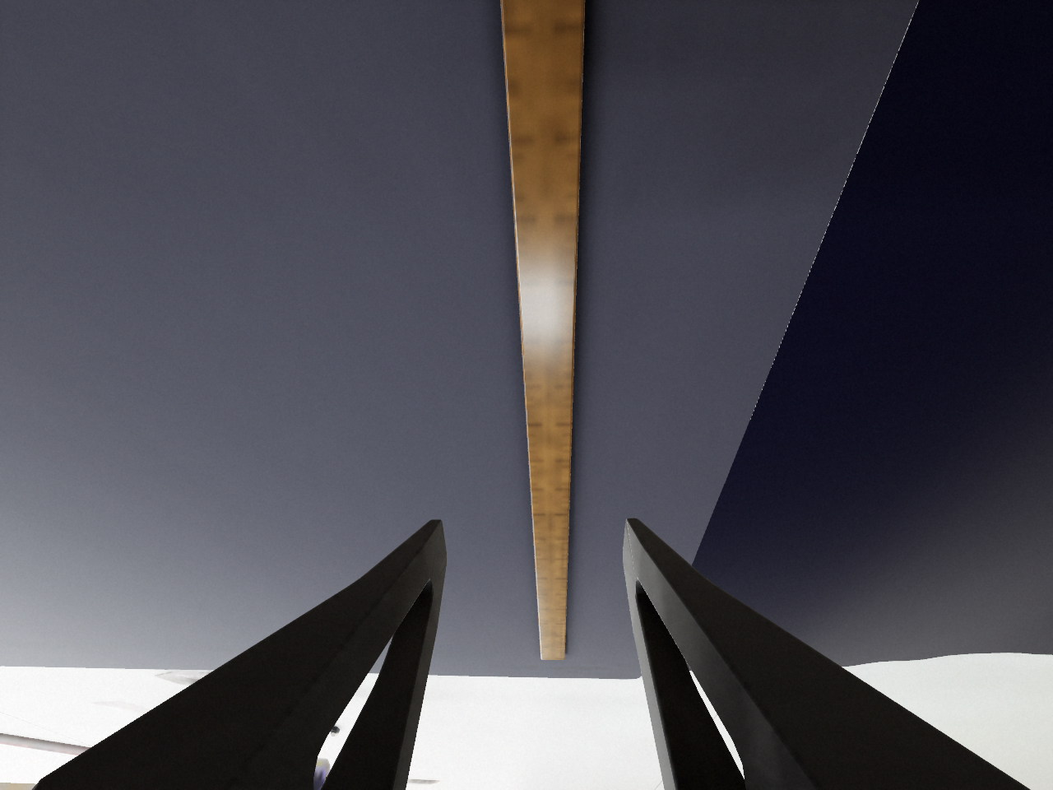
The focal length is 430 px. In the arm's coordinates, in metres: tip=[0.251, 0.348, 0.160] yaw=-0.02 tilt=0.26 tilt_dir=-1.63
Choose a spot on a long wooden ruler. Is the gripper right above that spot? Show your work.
Long wooden ruler: at (536, 155)
Going straight down, the gripper lands at: (537, 343)
Error right in the image ≈ 0.002 m
Error up in the image ≈ 0.073 m
Image right, in the arm's axes = (cos(yaw), sin(yaw)) = (cos(-0.02), sin(-0.02)) = (1.000, -0.020)
Image up, in the arm's axes = (-sin(yaw), cos(yaw)) = (0.020, 1.000)
Move = error right * image right + error up * image up = 0.002 * (1.000, -0.020) + 0.073 * (0.020, 1.000) = (0.003, 0.073) m
New position = tip + move = (0.251, 0.348) + (0.003, 0.073) = (0.254, 0.421) m
Length of the move = sqrt(0.003^2 + 0.073^2) = 0.073 m
Lined up (within 0.02 m)? 0.073 >= 0.02, so no
